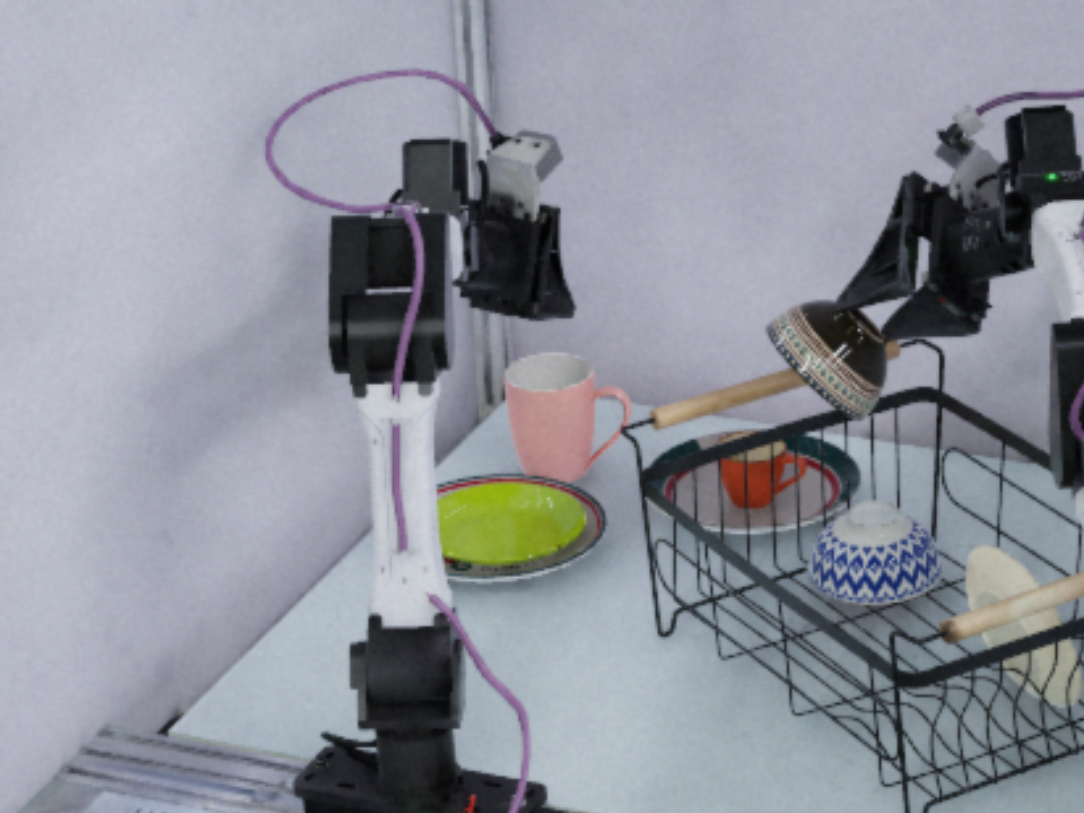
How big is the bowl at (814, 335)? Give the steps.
Actual size ≈ 10.4 cm
Edge pixels: (792, 305), (880, 394)
Size in the image = √((880 − 792)² + (394 − 305)²) = 125 px
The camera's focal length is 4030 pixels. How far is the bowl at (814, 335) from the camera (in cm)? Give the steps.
Depth = focal length × actual size / size in the image = 4030 × 10.4 / 125 = 335.3 cm
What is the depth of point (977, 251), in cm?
326.0
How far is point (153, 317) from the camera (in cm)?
333.9
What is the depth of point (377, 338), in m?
3.090
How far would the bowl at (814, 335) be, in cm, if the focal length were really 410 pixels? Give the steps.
Depth = focal length × actual size / size in the image = 410 × 10.4 / 125 = 34.1 cm
